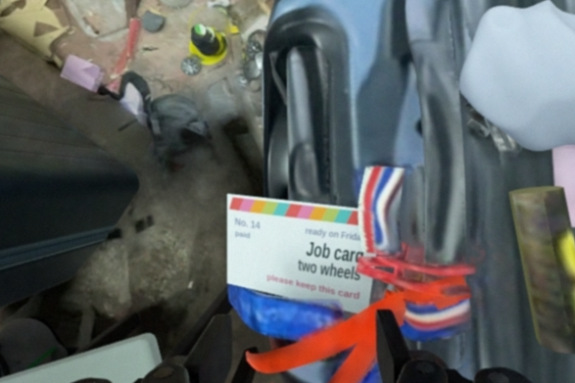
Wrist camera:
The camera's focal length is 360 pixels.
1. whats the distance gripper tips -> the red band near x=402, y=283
5.5 cm.
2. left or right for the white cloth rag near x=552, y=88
Right.
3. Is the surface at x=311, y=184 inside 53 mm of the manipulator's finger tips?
Nope.
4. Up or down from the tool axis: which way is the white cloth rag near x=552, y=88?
Up.
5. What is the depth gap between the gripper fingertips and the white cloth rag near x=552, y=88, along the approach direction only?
2.5 cm.
